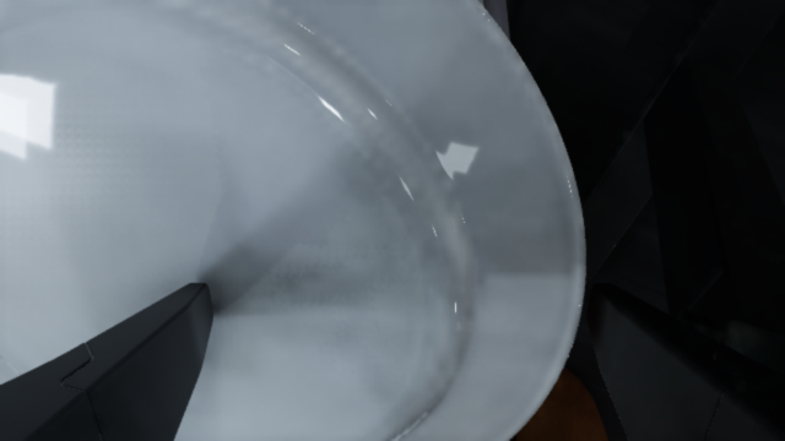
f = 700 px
Centering the tool tip on the point at (730, 257) calls for a sideways translation of 12.6 centimeters to the right.
Centering the tool tip on the point at (709, 195) calls for a sideways translation of 13.5 centimeters to the right.
Centering the tool tip on the point at (765, 233) calls for a sideways translation of 24.9 centimeters to the right.
The forward offset of the point at (709, 195) from the gripper's fingertips along the gripper's pointing direction is 13.5 centimeters.
The approach-axis offset between the TCP and the point at (730, 257) is 8.9 centimeters.
The point at (765, 233) appears at a camera distance of 47.2 centimeters.
